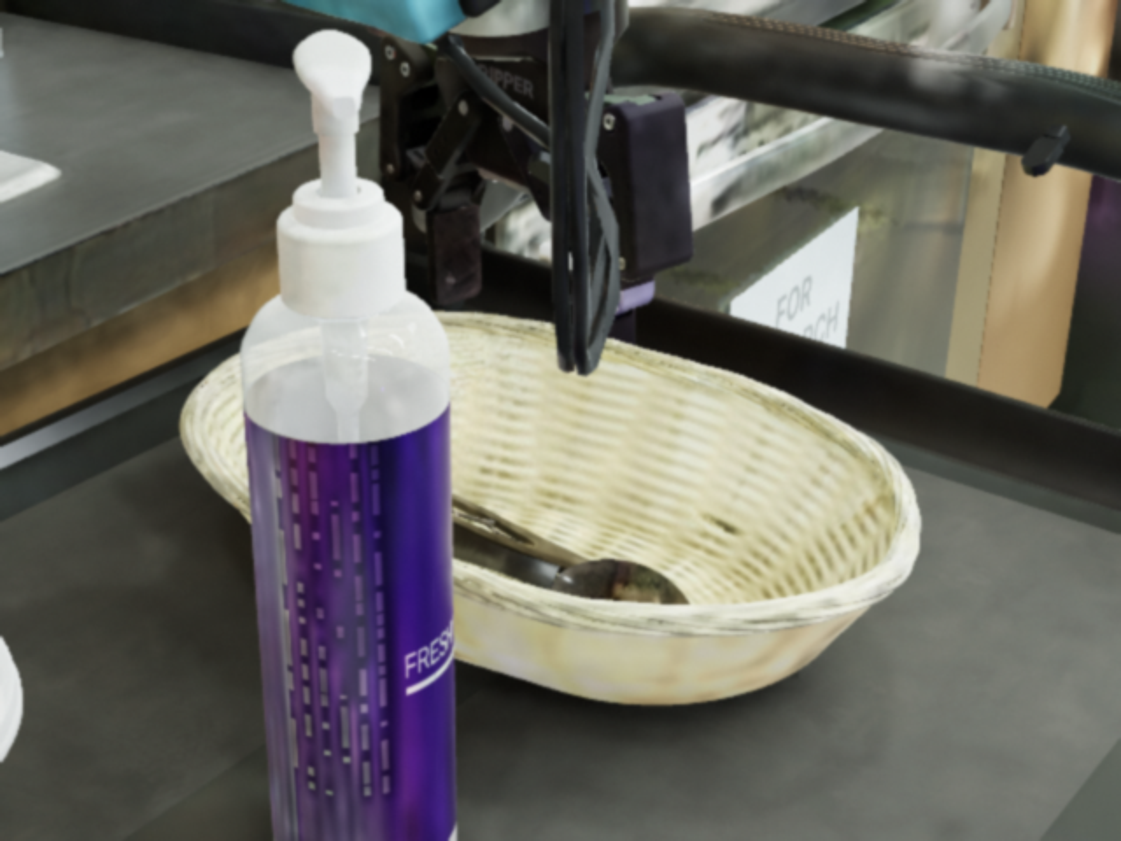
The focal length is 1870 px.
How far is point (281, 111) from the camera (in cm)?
93.0
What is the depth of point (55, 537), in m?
0.624
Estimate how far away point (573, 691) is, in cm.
53.6
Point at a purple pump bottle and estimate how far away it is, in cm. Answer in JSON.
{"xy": [386, 743], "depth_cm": 44.0}
